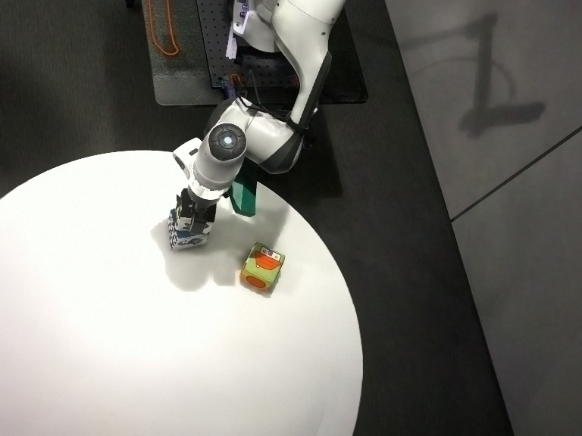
* **point [499, 213] z-depth:** 237 centimetres
* **the white patterned block near [177, 235] z-depth:** 147 centimetres
* **point [120, 23] z-depth:** 260 centimetres
* **point [223, 225] z-depth:** 160 centimetres
